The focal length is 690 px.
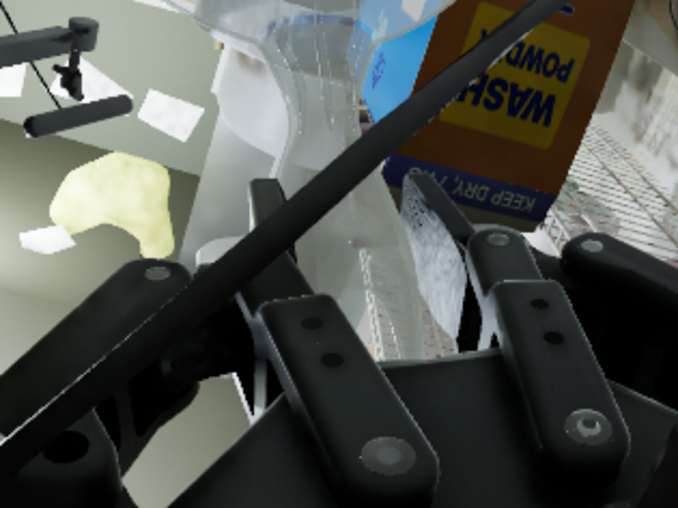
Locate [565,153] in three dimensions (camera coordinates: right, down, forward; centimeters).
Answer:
(18.4, -7.5, 53.6)

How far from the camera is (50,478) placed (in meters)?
0.073

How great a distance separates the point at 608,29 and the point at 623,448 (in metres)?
0.490

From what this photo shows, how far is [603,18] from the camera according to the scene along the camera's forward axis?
19.13 inches

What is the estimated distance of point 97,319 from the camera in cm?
10.2

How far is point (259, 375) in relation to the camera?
10.8 centimetres

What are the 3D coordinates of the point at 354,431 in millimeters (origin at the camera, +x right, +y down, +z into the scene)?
(2, 21, 78)

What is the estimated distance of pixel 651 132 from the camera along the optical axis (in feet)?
3.400

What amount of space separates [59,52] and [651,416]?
79.7 cm

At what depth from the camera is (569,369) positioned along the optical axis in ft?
0.294

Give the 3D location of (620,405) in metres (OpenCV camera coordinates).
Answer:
(0.040, 0.023, 0.092)

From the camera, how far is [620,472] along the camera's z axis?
80mm

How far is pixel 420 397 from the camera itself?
0.310 feet

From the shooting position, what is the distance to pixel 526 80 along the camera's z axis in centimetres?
49.8
